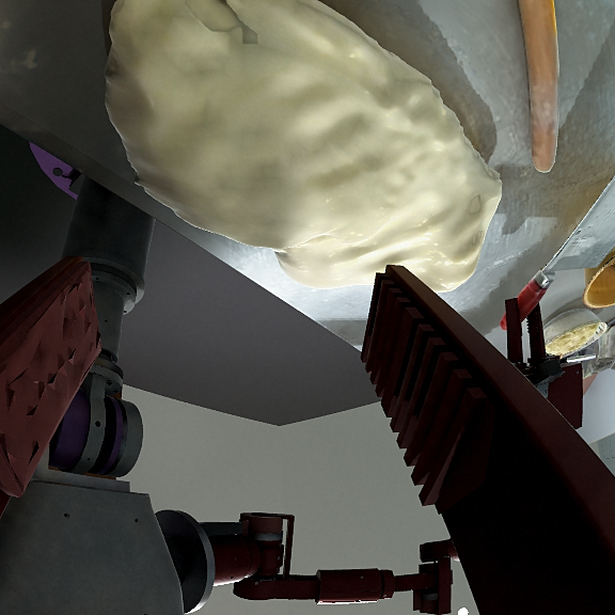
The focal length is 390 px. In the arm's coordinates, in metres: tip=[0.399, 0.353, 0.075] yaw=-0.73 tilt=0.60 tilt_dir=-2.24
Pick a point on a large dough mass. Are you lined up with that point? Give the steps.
Large dough mass: pixel (257, 115)
Spot straight below the gripper: (232, 23)
Error right in the picture ≈ 0.014 m
Error up in the picture ≈ -0.045 m
Picture right, in the arm's axes = (cos(yaw), sin(yaw)) = (cos(-0.73), sin(-0.73)) = (0.745, -0.667)
Picture up, in the arm's axes = (-sin(yaw), cos(yaw)) = (0.667, 0.745)
Move = error right * picture right + error up * picture up = 0.014 * (0.745, -0.667) + (-0.045) * (0.667, 0.745) = (-0.020, -0.043) m
Goal = tip + move = (0.399, 0.353) + (-0.020, -0.043) = (0.379, 0.310) m
Length of the move = sqrt((-0.020)^2 + (-0.043)^2) = 0.047 m
Lined up (within 0.02 m)? 0.047 >= 0.02, so no
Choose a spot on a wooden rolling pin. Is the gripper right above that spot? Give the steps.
Wooden rolling pin: pixel (545, 78)
Spot straight below the gripper: (232, 23)
Error right in the picture ≈ 0.242 m
Error up in the picture ≈ -0.010 m
Picture right, in the arm's axes = (cos(yaw), sin(yaw)) = (cos(-0.73), sin(-0.73)) = (0.745, -0.667)
Picture up, in the arm's axes = (-sin(yaw), cos(yaw)) = (0.667, 0.745)
Move = error right * picture right + error up * picture up = 0.242 * (0.745, -0.667) + (-0.010) * (0.667, 0.745) = (0.174, -0.169) m
Goal = tip + move = (0.399, 0.353) + (0.174, -0.169) = (0.573, 0.184) m
Length of the move = sqrt(0.174^2 + (-0.169)^2) = 0.243 m
Lined up (within 0.02 m)? 0.243 >= 0.02, so no
